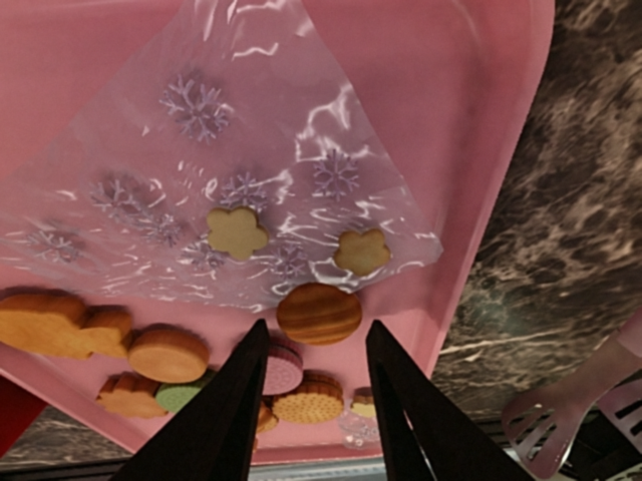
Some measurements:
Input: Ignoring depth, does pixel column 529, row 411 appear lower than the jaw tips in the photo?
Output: yes
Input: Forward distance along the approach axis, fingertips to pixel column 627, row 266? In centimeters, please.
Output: 1.2
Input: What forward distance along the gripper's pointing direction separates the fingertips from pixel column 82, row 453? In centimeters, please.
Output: 1.3
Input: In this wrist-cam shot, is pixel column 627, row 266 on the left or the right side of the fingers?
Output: right
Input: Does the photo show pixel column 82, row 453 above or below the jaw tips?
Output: below
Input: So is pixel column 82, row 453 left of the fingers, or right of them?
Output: left
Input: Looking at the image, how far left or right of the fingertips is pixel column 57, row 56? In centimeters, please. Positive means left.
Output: 6.2
